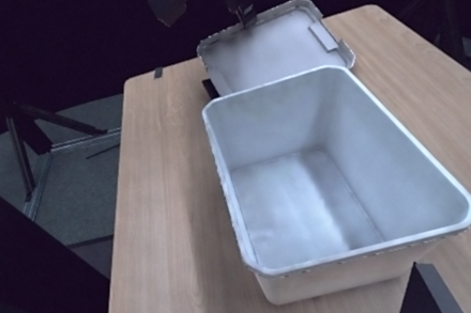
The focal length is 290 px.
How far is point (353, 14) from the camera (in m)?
0.642
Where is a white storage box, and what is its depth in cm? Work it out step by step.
Pixel: (379, 197)
Edges: (312, 68), (374, 282)
Span in the image = sqrt((374 - 312)**2 + (282 - 68)**2) = 223 px
Actual span ~ 25.3 cm
Distance from the camera = focal length * actual span / span in the image = 290 * 25.3 / 223 = 32.9 cm
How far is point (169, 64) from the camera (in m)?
1.730
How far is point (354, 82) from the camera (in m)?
0.320
